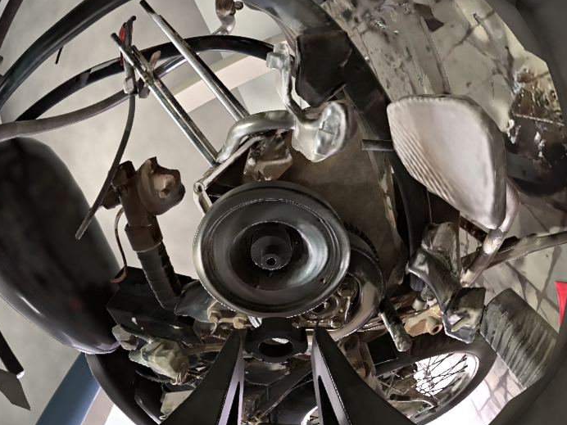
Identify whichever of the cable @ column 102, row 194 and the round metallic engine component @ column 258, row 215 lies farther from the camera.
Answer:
the cable
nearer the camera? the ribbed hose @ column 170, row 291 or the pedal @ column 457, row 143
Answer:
the pedal
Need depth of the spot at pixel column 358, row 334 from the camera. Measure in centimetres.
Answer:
29.2 cm
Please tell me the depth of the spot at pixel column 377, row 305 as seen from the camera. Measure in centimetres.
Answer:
21.7 cm
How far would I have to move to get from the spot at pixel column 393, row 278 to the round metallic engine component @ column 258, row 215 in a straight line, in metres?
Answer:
0.192 m
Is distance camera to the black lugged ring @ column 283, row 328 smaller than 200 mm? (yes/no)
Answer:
yes
